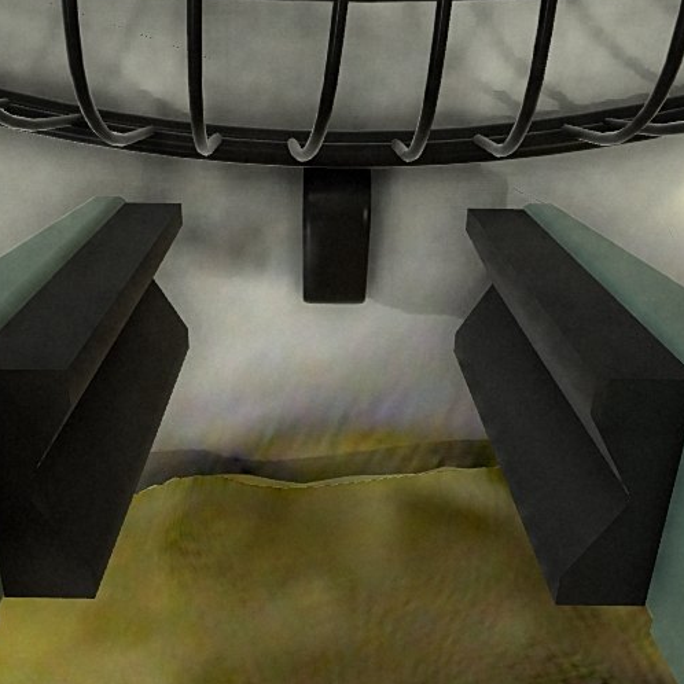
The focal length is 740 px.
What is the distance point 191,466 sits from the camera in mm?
126

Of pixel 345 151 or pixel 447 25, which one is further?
pixel 345 151

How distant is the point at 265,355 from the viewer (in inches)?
4.63

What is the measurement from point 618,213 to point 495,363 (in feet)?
0.118

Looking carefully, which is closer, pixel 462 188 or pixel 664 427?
pixel 664 427

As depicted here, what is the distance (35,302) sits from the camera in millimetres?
64

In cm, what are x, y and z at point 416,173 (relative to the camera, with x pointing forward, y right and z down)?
(10.6, 1.1, -2.4)

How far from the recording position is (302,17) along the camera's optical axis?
0.097 meters

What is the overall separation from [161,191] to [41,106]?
0.064 ft

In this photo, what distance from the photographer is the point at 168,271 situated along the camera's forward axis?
0.365 feet

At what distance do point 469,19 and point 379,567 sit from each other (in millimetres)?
79

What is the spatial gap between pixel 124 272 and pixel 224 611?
0.202 feet

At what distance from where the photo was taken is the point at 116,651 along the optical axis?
0.114 meters

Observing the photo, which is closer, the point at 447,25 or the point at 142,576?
the point at 447,25

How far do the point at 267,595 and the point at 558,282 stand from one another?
6.7cm

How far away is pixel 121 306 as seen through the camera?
0.068 metres

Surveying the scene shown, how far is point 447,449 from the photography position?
0.126 metres

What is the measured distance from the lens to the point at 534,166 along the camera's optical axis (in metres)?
0.106

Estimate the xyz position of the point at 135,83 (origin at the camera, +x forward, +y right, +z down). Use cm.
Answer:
(10.0, -2.9, -3.6)

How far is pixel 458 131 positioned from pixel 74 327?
0.062m

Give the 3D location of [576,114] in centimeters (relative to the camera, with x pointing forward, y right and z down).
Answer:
(10.1, 3.2, -3.1)
